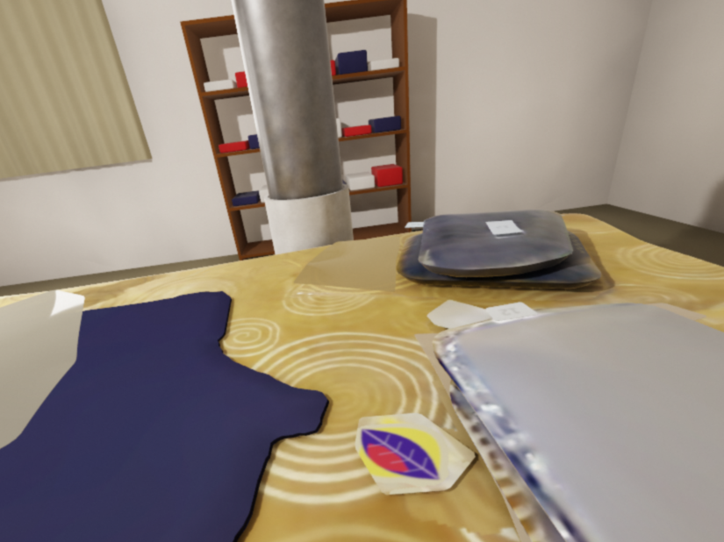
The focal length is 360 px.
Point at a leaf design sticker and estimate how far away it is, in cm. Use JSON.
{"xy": [409, 445], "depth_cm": 22.1}
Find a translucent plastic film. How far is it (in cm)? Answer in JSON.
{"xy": [358, 273], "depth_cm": 45.8}
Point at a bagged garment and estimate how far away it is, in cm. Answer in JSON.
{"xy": [527, 241], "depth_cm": 38.9}
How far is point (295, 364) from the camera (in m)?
0.31
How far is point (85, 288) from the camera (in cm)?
56.0
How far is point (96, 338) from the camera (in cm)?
38.6
